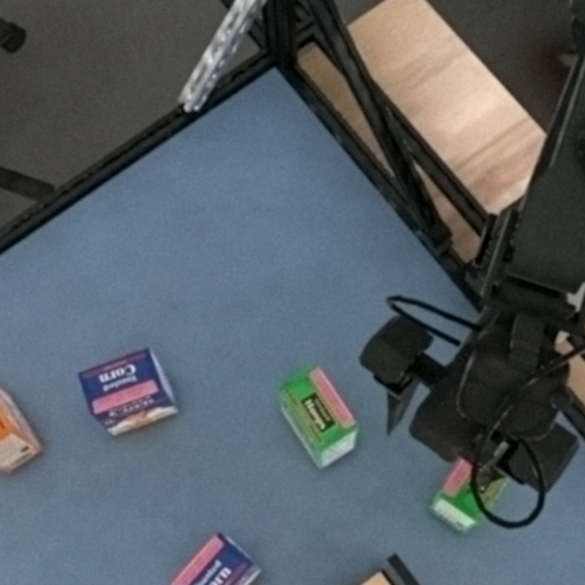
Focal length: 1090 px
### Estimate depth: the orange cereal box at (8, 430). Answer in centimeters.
~103.0 cm

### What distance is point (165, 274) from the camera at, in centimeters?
~119.7 cm

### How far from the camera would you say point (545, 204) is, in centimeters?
~77.3 cm

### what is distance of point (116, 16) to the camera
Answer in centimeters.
~215.5 cm

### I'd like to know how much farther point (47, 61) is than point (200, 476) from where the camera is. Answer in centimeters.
~100.1 cm

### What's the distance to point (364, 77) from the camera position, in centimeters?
~106.9 cm

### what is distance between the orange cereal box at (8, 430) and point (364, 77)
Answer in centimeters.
~48.4 cm

